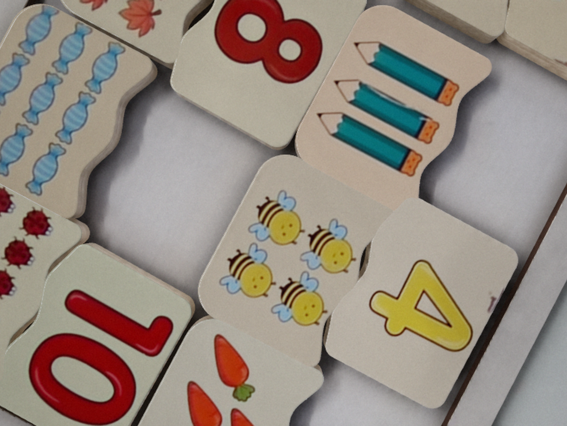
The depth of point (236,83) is 130 millimeters.
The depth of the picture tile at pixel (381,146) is 131 millimeters.
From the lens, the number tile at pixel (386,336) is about 131 millimeters away.
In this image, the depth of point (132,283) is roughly 130 millimeters.
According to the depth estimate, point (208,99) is 130 millimeters from the camera.
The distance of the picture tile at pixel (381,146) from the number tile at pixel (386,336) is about 37 millimeters.
